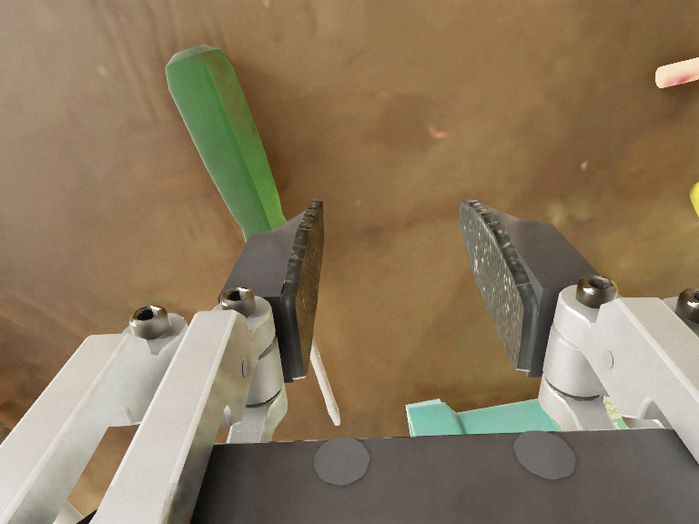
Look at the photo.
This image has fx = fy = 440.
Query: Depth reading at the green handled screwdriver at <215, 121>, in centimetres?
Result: roughly 15.8 centimetres
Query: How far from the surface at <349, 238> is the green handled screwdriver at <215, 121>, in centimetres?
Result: roughly 7.7 centimetres
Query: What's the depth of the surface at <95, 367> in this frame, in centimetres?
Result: roughly 5.1 centimetres
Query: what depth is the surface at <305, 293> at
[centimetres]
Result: roughly 9.0 centimetres
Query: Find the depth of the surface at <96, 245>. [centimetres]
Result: roughly 20.2 centimetres
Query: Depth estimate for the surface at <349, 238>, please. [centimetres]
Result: roughly 20.3 centimetres
